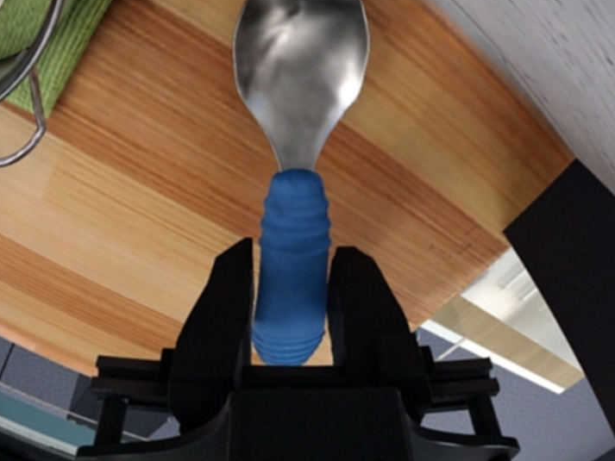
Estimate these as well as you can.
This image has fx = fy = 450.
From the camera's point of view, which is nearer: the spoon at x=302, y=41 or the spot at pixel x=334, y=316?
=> The spoon at x=302, y=41
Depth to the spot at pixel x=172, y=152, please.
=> 15.1 cm
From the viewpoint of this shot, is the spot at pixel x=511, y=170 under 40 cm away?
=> Yes
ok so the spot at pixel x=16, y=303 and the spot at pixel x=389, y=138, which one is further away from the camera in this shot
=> The spot at pixel x=16, y=303
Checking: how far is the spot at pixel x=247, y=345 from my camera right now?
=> 10.7 cm
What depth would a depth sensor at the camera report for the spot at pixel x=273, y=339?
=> 13.7 cm
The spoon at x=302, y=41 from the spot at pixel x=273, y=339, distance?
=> 8.7 cm
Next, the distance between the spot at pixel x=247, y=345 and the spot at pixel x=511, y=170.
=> 12.6 cm
